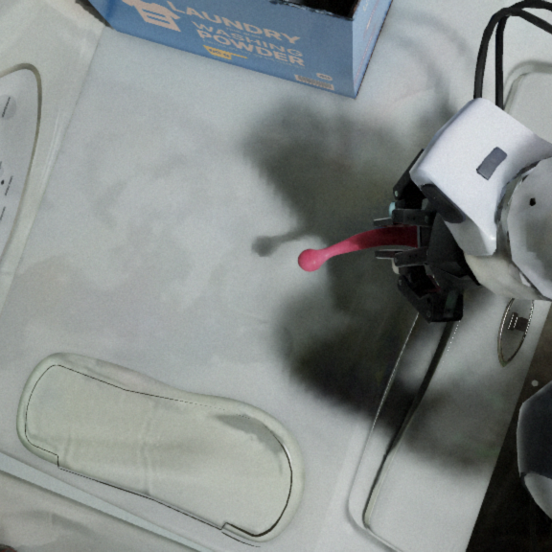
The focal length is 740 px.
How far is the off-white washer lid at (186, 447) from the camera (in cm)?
80.2
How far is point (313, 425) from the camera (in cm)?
76.8
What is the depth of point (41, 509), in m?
0.82
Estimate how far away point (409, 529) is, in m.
0.78
